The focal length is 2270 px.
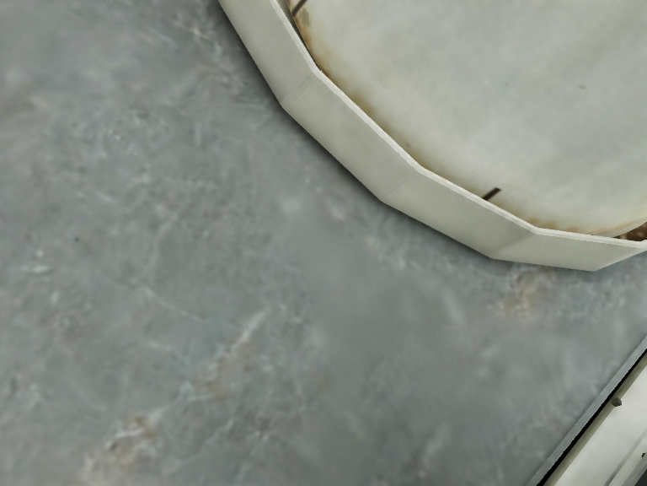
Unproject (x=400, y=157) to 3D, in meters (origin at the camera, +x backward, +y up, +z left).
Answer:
(-0.519, 0.020, -0.018)

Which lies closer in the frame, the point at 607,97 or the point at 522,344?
the point at 607,97

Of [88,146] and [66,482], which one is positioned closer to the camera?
[66,482]

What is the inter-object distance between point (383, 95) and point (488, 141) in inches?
1.06

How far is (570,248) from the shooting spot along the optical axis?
54.2 cm

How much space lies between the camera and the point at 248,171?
517 millimetres

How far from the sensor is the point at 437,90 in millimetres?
520

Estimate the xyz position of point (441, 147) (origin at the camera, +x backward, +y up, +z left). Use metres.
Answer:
(-0.531, 0.022, -0.028)

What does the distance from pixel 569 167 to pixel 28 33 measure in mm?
128

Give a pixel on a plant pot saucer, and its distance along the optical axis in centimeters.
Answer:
[400,175], 52.3 centimeters

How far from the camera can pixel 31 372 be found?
0.456 metres

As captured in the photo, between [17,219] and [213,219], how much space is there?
0.163 feet

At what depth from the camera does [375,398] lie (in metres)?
0.502

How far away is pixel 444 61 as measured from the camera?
20.21 inches

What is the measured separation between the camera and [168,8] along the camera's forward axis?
1.738 ft

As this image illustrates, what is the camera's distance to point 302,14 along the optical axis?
0.540 m

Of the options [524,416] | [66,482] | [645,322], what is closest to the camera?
[66,482]

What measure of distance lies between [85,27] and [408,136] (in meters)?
0.080
